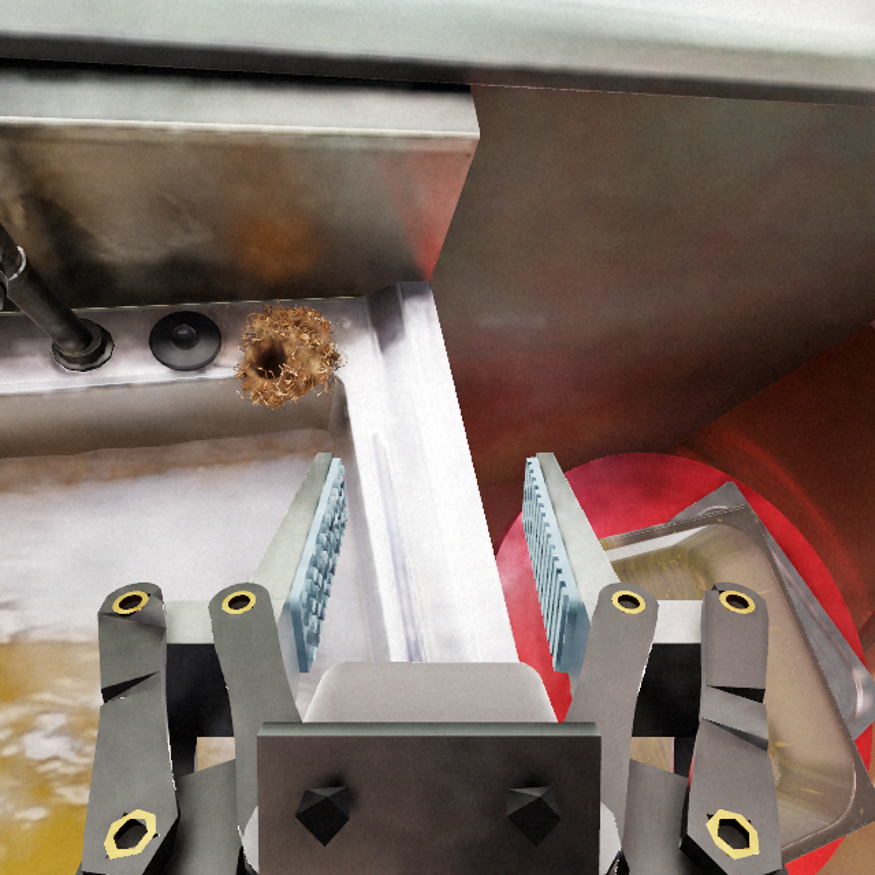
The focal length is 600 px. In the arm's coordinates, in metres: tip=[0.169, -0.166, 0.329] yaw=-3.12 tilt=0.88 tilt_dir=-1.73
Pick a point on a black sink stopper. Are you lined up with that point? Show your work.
Black sink stopper: pixel (201, 334)
Spot straight below the gripper: (345, 608)
Error right in the picture ≈ -0.118 m
Error up in the picture ≈ 0.169 m
Picture right, in the arm's axes = (cos(yaw), sin(yaw)) = (cos(-3.12), sin(-3.12)) = (-1.000, -0.022)
Picture up, in the arm's axes = (-sin(yaw), cos(yaw)) = (0.022, -1.000)
Move = error right * picture right + error up * picture up = -0.118 * (-1.000, -0.022) + 0.169 * (0.022, -1.000) = (0.122, -0.166) m
Goal = tip + move = (0.169, -0.166) + (0.122, -0.166) = (0.291, -0.332) m
Distance to move = sqrt(0.122^2 + (-0.166)^2) = 0.206 m
Lined up (within 0.02 m)? 0.206 >= 0.02, so no
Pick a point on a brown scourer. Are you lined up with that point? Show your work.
Brown scourer: pixel (289, 338)
Spot straight below the gripper: (345, 608)
Error right in the picture ≈ -0.059 m
Error up in the picture ≈ 0.162 m
Picture right, in the arm's axes = (cos(yaw), sin(yaw)) = (cos(-3.12), sin(-3.12)) = (-1.000, -0.022)
Picture up, in the arm's axes = (-sin(yaw), cos(yaw)) = (0.022, -1.000)
Move = error right * picture right + error up * picture up = -0.059 * (-1.000, -0.022) + 0.162 * (0.022, -1.000) = (0.063, -0.161) m
Goal = tip + move = (0.169, -0.166) + (0.063, -0.161) = (0.232, -0.327) m
Distance to move = sqrt(0.063^2 + (-0.161)^2) = 0.173 m
Lined up (within 0.02 m)? 0.173 >= 0.02, so no
